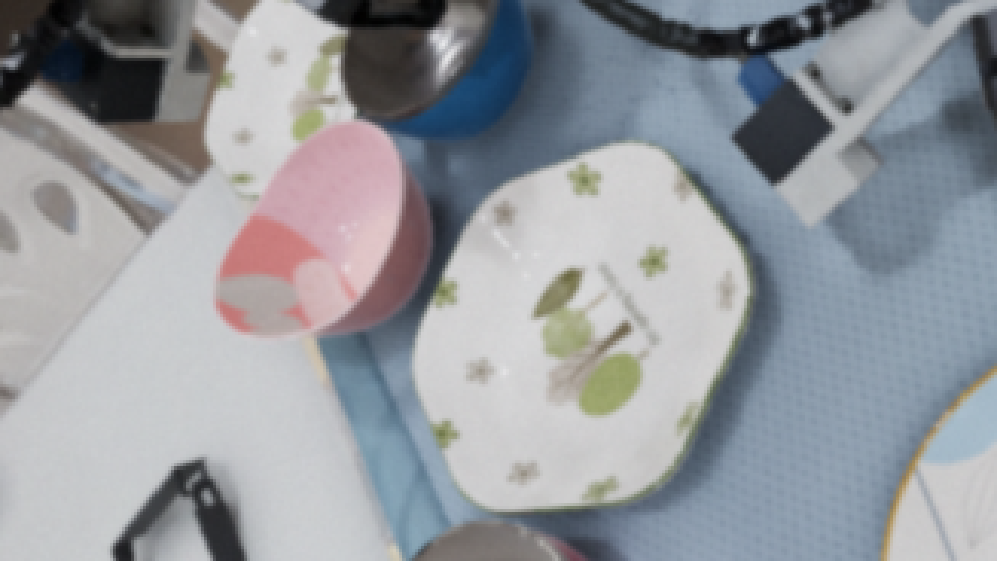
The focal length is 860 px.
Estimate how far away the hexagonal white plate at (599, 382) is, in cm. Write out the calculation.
Physical size ≈ 19.6 cm
Opposite edges: (493, 514), (666, 149)
Size in the image = √((666 - 493)² + (514 - 149)²) = 404 px
Depth = focal length × physical size / size in the image = 860 × 19.6 / 404 = 41.7 cm
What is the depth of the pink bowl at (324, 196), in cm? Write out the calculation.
Physical size ≈ 13.4 cm
Opposite edges: (275, 341), (396, 149)
Size in the image = √((396 - 275)² + (341 - 149)²) = 227 px
Depth = focal length × physical size / size in the image = 860 × 13.4 / 227 = 50.8 cm
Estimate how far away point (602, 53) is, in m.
0.496
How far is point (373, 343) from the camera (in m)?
0.545
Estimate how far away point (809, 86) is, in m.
0.288
